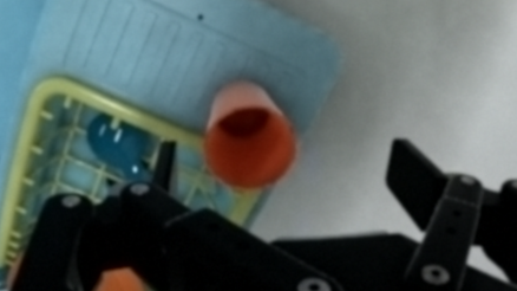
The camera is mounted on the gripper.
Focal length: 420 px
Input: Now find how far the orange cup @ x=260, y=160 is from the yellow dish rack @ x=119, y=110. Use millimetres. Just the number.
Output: 82
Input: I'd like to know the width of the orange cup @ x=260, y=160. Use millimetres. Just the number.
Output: 40
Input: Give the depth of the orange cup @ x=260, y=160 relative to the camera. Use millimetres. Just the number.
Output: 205
